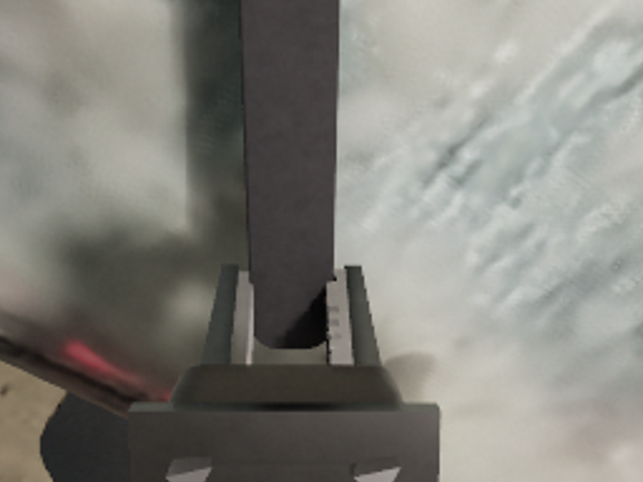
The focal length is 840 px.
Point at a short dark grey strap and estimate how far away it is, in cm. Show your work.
Position in the image: (285, 272)
Opposite edges: (244, 131), (335, 131)
Apparent span = 335 − 244 = 91 px
Physical span ≈ 1.7 cm
Distance from the camera = focal length × physical span ÷ apparent span = 840 × 1.7 ÷ 91 = 15.7 cm
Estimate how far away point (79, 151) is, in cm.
21.6
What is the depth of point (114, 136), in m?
0.214
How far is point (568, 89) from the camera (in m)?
0.206
